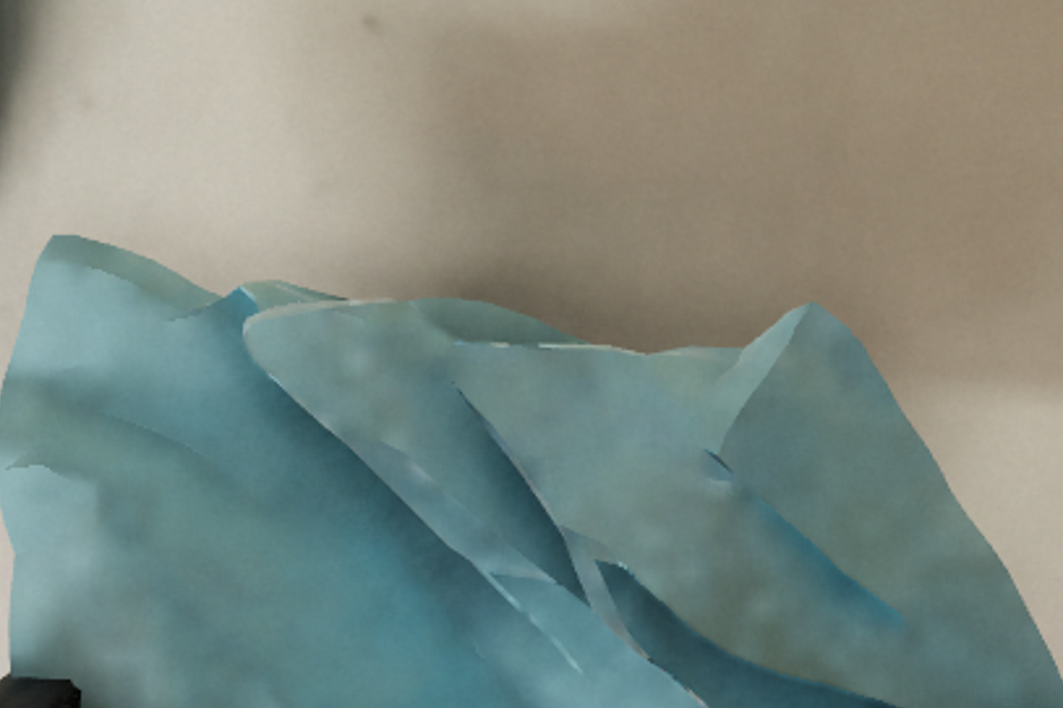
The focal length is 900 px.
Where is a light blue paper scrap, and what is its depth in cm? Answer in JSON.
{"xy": [588, 633], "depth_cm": 8.4}
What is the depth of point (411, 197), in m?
0.109
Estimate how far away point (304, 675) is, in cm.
7.4
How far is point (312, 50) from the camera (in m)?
0.106
